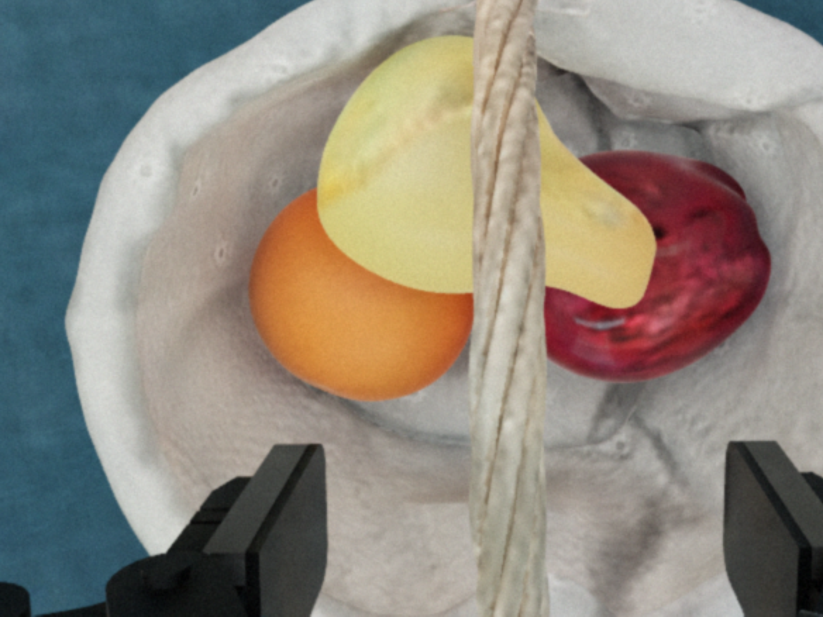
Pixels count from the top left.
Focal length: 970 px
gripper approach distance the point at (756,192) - 7 inches
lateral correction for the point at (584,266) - right
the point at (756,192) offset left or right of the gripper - 3 inches right
